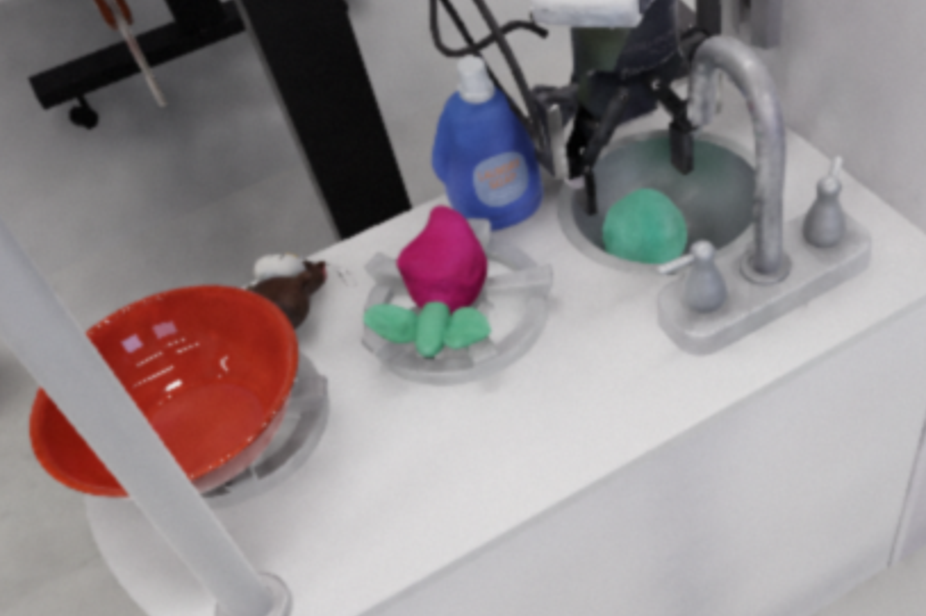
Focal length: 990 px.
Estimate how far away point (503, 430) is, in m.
0.635
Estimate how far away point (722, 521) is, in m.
0.749
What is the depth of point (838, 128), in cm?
73.4
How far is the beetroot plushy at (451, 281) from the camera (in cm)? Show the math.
True span ≈ 8.5 cm
Opposite edges: (414, 345), (477, 238)
Span in the image = √((477 - 414)² + (345 - 238)²) = 124 px
Depth = focal length · true span / span in the image = 990 · 8.5 / 124 = 67.9 cm
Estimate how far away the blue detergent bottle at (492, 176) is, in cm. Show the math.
True span ≈ 10.8 cm
Opposite edges: (453, 93), (515, 225)
Span in the image = √((515 - 453)² + (225 - 93)²) = 146 px
Depth = focal length · true span / span in the image = 990 · 10.8 / 146 = 73.2 cm
